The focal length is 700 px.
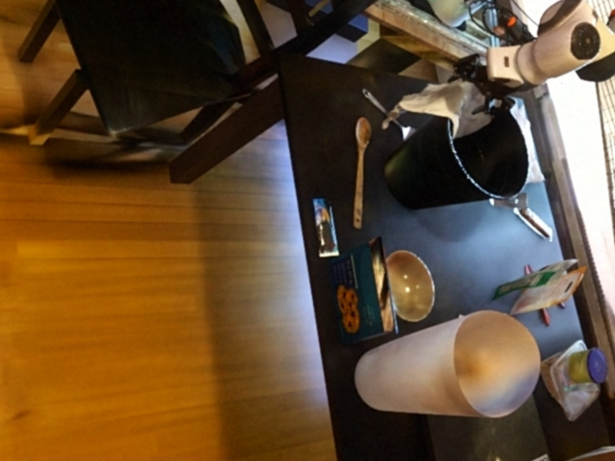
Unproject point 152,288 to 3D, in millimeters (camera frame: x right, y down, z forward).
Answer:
(-472, 176, 2147)

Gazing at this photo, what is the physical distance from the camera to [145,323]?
6.905ft

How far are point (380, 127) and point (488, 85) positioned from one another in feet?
1.366

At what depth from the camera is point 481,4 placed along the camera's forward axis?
1980 mm

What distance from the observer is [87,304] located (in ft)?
6.619

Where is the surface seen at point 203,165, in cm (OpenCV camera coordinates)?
(-32.1, -20.2, 215.8)

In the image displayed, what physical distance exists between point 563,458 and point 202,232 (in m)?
1.246

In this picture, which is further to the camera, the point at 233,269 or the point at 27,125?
the point at 233,269

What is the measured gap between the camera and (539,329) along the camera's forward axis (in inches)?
77.69

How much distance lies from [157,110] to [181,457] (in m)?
1.000

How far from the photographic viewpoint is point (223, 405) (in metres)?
2.185

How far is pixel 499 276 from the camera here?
193.7 centimetres

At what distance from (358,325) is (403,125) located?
62.5 cm

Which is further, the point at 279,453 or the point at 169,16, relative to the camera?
the point at 279,453

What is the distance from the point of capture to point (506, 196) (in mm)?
1599

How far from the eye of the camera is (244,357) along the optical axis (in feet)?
7.453

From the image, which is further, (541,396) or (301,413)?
(301,413)
